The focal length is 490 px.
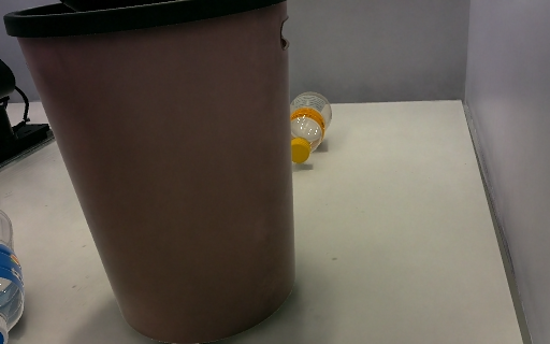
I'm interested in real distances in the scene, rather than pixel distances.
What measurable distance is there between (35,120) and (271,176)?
0.811m

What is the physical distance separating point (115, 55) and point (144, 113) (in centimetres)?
3.7

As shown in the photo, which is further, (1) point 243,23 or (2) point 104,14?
(1) point 243,23

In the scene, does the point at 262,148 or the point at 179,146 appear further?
the point at 262,148

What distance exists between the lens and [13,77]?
32.23 inches

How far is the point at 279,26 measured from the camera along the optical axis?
331mm

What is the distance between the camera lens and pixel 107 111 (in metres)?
0.295

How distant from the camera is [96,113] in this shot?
298mm

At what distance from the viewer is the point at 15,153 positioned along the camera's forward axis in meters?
0.853

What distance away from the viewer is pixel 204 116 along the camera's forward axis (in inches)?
11.94

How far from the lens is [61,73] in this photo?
0.293m

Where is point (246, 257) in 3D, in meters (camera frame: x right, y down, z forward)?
(-0.021, 0.062, 0.361)

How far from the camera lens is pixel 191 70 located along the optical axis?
0.289 m

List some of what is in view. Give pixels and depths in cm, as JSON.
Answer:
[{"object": "clear plastic bottle", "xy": [313, 112], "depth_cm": 71.2}, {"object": "brown bin", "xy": [153, 182], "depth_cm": 31.5}]

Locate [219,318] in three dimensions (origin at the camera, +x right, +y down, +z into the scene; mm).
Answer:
(-42, 111, 373)

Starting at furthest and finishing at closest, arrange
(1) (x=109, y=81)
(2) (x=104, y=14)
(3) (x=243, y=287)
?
(3) (x=243, y=287), (1) (x=109, y=81), (2) (x=104, y=14)

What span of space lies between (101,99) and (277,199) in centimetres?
14.5

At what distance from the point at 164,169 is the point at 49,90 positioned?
8.6cm
